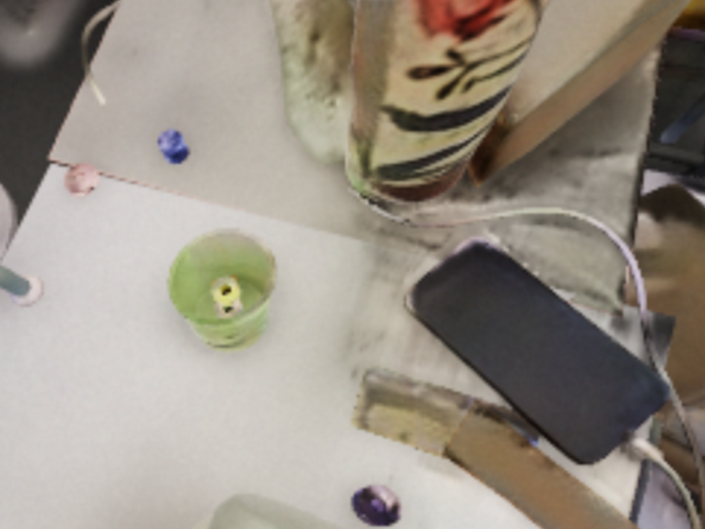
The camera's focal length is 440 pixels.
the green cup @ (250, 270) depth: 35.1 centimetres.
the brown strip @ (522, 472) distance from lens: 32.8 centimetres.
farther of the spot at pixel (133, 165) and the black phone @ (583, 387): The spot at pixel (133, 165).
